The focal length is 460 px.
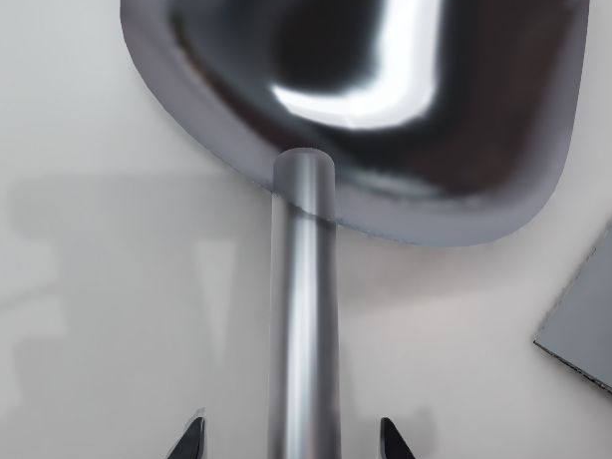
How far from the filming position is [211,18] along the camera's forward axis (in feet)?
0.479

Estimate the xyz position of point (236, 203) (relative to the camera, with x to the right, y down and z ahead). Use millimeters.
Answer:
(-25, -10, 165)

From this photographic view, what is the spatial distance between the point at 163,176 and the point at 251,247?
41mm

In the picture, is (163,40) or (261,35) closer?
(163,40)

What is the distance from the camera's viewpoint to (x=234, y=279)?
0.166m

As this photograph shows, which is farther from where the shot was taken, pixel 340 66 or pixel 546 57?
pixel 340 66

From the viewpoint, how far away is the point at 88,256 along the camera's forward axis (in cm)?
16.4

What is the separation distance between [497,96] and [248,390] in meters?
0.134

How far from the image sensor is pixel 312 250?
0.110 meters

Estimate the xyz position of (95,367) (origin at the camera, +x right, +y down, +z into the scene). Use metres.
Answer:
(-0.077, 0.050, 0.165)

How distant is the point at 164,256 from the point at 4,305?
6.0cm

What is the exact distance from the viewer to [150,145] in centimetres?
16.3

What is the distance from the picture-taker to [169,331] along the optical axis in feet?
0.543

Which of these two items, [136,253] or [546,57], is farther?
[136,253]

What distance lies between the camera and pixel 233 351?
16.6 centimetres

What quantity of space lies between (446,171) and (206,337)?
0.337ft

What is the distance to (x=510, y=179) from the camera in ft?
0.457

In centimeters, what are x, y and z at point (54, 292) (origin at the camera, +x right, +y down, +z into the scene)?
(-9.1, 2.3, 16.4)

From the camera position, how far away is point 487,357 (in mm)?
169

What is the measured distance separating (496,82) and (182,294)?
0.131 m

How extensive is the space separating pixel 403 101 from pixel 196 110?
73 millimetres
